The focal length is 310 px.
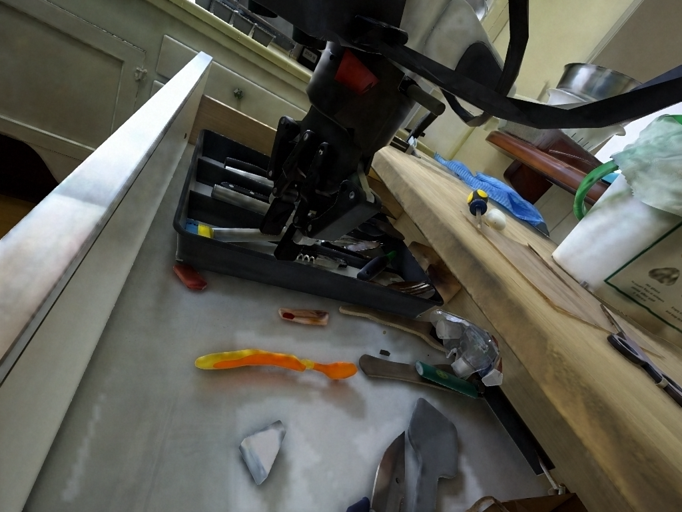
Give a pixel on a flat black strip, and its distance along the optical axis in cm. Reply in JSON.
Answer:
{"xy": [527, 446], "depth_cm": 37.1}

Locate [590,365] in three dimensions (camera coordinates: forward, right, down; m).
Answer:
(0.191, 0.153, 0.067)

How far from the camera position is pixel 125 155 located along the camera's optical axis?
17.4 cm

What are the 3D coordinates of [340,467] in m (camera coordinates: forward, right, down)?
(0.262, -0.001, 0.178)

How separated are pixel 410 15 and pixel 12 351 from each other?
0.223 m

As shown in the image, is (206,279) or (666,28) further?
(666,28)

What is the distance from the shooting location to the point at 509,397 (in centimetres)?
46.3

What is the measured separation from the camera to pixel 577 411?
175 mm

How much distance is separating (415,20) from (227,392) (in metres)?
0.297

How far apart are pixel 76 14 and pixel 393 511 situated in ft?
4.166

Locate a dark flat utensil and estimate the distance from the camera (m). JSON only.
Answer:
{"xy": [367, 361], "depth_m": 0.370}

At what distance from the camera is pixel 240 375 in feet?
0.918

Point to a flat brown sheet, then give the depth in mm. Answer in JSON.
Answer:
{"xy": [574, 306], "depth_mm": 293}

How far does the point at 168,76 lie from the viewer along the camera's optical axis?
947mm

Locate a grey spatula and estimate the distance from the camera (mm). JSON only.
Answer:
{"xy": [439, 444], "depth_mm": 324}

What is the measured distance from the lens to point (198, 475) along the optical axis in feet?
0.686

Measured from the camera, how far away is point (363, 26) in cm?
11.7

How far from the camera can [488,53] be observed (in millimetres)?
186

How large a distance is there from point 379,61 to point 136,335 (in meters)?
0.278

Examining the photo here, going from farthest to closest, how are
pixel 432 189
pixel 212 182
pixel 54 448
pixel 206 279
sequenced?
pixel 212 182 → pixel 432 189 → pixel 206 279 → pixel 54 448

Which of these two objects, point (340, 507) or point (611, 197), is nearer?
point (340, 507)
